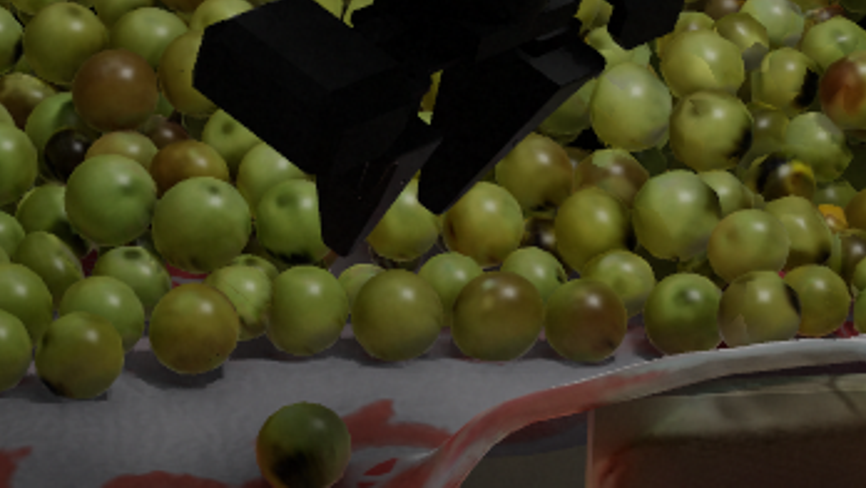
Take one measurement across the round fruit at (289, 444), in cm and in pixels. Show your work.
Real span ~ 3.2 cm
Edge pixels: (256, 444), (350, 444)
Span in pixels = 350 - 256 = 94 px
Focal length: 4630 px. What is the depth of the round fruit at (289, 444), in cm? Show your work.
Distance = focal length * real span / span in pixels = 4630 * 3.2 / 94 = 157.6 cm
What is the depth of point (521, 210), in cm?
177.8
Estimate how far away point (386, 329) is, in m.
1.68
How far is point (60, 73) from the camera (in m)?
1.82
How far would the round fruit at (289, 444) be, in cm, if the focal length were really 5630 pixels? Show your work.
Distance = focal length * real span / span in pixels = 5630 * 3.2 / 94 = 191.7 cm
